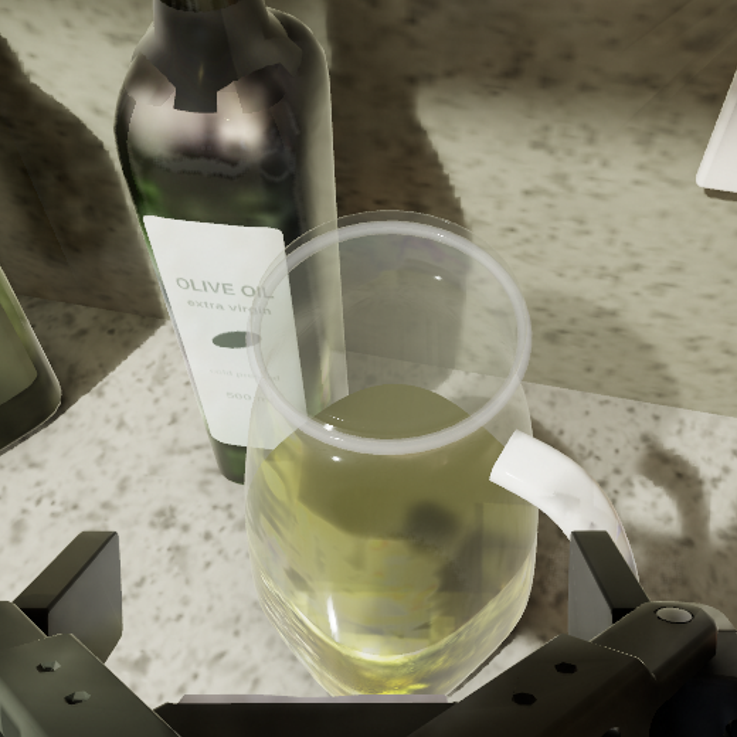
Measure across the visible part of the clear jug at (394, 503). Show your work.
Actual span ~ 10.8 cm
Opposite edges: (245, 504), (610, 502)
Span in pixels = sqrt((610 - 245)**2 + (504 - 502)**2) = 365 px
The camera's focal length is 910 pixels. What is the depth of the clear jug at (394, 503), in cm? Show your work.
Distance from the camera = focal length * actual span / span in pixels = 910 * 10.8 / 365 = 26.9 cm
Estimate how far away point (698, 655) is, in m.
0.122
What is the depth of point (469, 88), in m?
0.302
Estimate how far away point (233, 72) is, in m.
0.228
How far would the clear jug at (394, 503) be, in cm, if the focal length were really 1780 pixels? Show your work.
Distance from the camera = focal length * actual span / span in pixels = 1780 * 10.8 / 365 = 52.7 cm
